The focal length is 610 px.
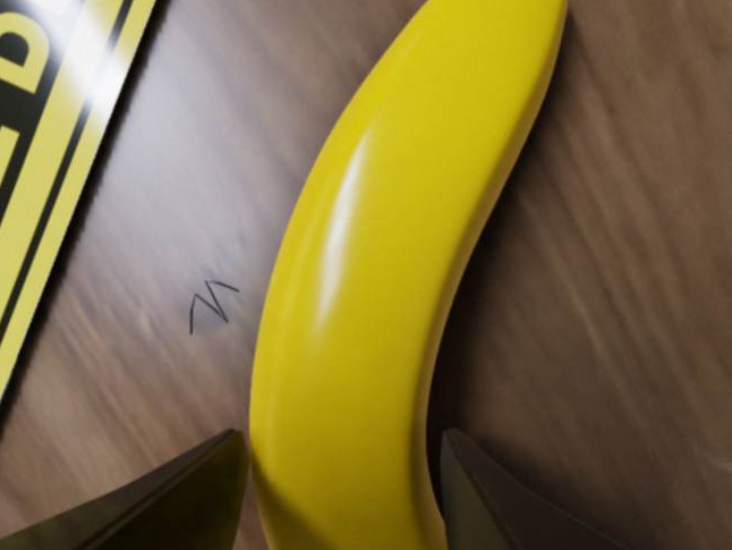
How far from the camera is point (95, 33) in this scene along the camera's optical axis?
124mm

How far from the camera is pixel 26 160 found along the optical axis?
0.414ft

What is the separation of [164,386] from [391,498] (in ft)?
0.195

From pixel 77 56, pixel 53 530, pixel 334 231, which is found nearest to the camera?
pixel 53 530

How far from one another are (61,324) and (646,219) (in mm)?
130

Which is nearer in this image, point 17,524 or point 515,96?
point 515,96

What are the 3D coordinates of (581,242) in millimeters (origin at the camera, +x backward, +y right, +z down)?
(-134, 48, -7)

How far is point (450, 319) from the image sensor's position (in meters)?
0.135

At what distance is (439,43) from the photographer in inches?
3.91

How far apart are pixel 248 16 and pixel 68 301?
7.1cm

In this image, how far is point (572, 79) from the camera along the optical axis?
0.428ft

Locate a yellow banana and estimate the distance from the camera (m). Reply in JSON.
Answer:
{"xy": [320, 407], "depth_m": 0.100}

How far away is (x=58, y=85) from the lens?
0.410 feet

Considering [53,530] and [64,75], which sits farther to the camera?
[64,75]

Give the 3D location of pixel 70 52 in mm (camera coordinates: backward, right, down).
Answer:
(-124, -58, -44)

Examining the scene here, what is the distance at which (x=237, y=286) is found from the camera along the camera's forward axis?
0.133 meters

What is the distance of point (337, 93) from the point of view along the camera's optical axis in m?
0.130

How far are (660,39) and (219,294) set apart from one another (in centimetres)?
10.9
